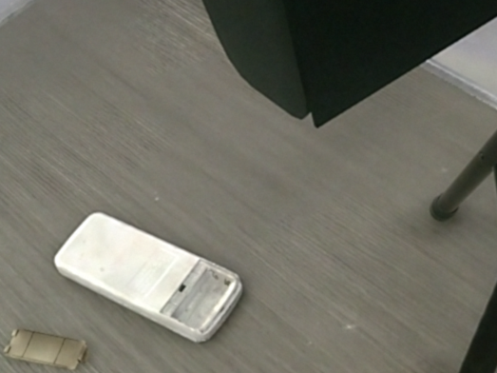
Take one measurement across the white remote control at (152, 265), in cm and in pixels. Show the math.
Actual span ≈ 5.5 cm
Edges: (131, 309), (165, 241)
Apparent span = √((165 − 131)² + (309 − 241)²) = 76 px
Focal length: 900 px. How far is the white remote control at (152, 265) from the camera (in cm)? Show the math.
Depth = focal length × actual span ÷ apparent span = 900 × 5.5 ÷ 76 = 65.1 cm
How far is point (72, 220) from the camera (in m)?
0.684
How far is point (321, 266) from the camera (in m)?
0.615
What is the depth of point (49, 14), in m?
0.829
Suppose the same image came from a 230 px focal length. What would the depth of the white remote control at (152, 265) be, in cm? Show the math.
Depth = focal length × actual span ÷ apparent span = 230 × 5.5 ÷ 76 = 16.6 cm
